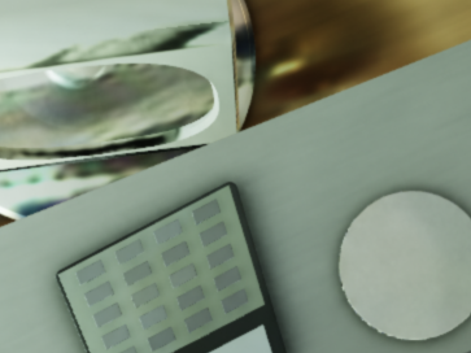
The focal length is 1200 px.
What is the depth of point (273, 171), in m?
0.933
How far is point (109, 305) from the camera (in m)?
0.896
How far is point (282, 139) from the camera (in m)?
0.936
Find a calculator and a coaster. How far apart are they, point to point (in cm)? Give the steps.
Calculator: at (156, 312), depth ≈ 89.7 cm
Coaster: at (391, 245), depth ≈ 92.7 cm
Offset in the image plane ≈ 18.3 cm
Depth offset = 92.7 − 89.7 = 3.0 cm
Straight-line distance = √(offset in the image plane² + depth offset²) = √(18.3² + 3.0²) = 18.5 cm
